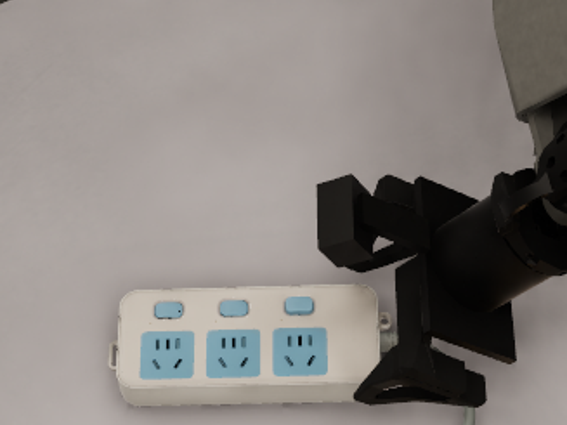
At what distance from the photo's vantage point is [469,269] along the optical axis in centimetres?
90.0

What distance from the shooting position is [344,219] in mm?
877

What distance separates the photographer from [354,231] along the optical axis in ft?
2.859

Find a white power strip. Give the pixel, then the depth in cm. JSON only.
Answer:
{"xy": [316, 344], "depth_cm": 100.8}

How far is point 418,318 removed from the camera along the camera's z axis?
0.910 meters

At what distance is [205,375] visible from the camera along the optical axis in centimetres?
99.9

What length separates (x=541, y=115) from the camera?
887 millimetres
